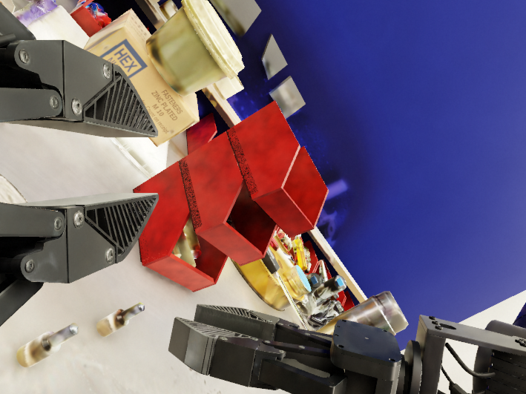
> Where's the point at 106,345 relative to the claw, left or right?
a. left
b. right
a. left
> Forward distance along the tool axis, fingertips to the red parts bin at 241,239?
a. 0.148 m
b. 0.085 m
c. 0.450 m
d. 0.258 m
d. 0.258 m
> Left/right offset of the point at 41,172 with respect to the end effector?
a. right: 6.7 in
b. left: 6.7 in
b. left: 6.7 in
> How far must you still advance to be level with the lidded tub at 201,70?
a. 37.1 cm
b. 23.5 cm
a. 37.1 cm
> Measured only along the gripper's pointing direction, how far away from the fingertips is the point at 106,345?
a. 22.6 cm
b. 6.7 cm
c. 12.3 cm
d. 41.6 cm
c. 12.3 cm
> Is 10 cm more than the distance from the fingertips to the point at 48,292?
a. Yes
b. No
b. No
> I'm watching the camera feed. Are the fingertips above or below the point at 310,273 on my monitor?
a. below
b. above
b. above
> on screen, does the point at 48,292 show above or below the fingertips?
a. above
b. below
b. below
